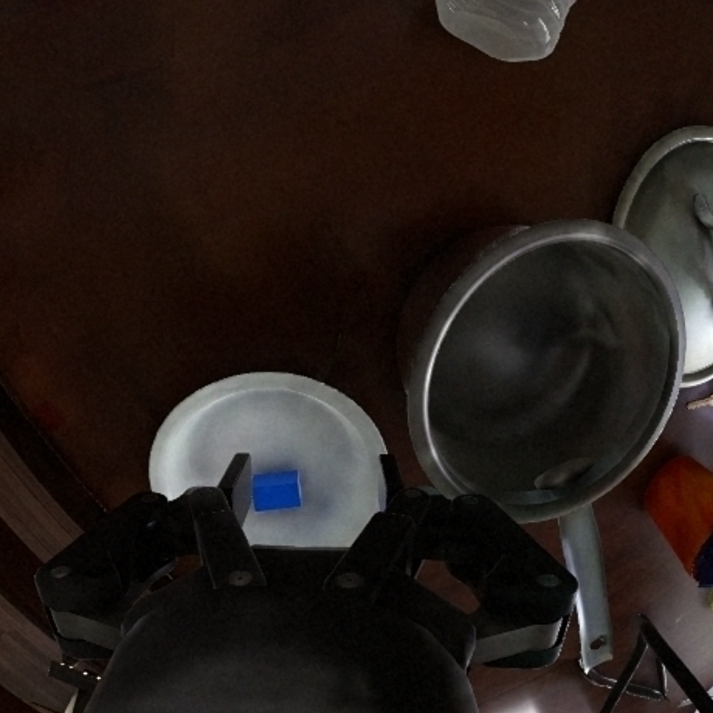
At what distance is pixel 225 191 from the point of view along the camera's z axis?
0.243 meters

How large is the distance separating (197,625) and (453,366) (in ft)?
0.799

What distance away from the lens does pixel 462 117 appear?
0.245m

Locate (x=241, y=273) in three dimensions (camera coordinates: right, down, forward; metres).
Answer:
(-0.061, -0.045, 0.258)

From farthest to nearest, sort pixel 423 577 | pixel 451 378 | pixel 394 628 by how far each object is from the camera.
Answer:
pixel 423 577 > pixel 451 378 > pixel 394 628

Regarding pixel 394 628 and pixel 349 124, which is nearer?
pixel 394 628

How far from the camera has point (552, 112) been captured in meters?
0.249

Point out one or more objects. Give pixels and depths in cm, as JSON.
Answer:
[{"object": "blue toy brick", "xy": [264, 499], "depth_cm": 27.9}, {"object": "steel saucepan", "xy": [521, 315], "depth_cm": 28.5}, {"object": "orange cup", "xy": [701, 498], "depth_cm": 29.9}]

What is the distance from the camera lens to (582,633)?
0.891 ft

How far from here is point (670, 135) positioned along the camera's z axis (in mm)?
254

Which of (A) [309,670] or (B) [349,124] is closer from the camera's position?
(A) [309,670]

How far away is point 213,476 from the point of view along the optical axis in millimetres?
293

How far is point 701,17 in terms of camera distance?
9.13 inches

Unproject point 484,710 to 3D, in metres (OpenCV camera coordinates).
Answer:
(0.150, 0.398, 0.450)

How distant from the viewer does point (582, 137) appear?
0.256 meters

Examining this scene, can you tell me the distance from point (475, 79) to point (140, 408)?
26.8cm

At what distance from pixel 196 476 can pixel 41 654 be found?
69.31 inches

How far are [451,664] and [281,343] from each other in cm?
22.0
